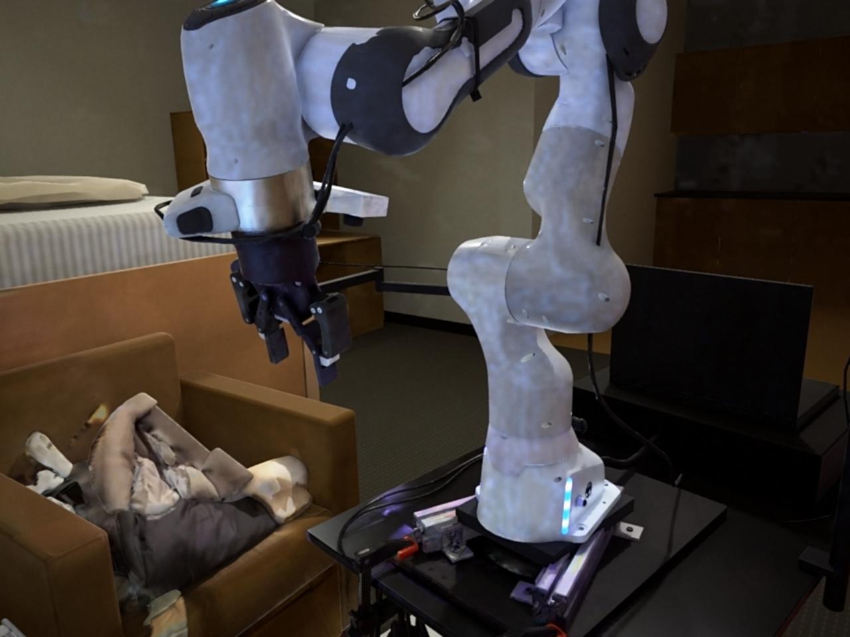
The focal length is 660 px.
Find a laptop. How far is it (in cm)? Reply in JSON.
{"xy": [716, 342], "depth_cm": 119.1}
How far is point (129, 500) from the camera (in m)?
1.39
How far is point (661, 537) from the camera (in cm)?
96.0
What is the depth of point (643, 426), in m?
1.26
